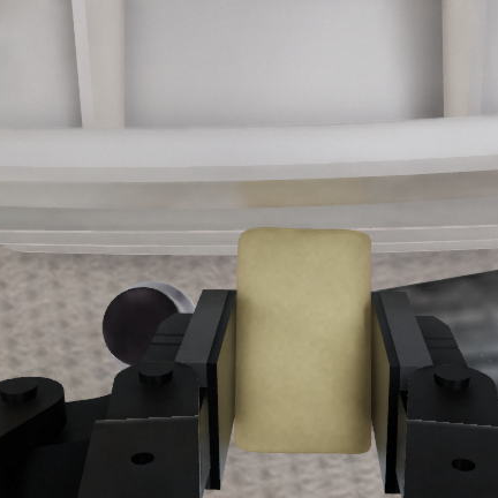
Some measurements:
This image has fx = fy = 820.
Question: What's the z-distance of the yellow sponge from the camera?
Answer: about 15.0 cm

Question: i wonder if the yellow sponge is wider than 5 cm
True or false?
Answer: false

Question: How long do you think the yellow sponge is?
Answer: about 4.1 cm

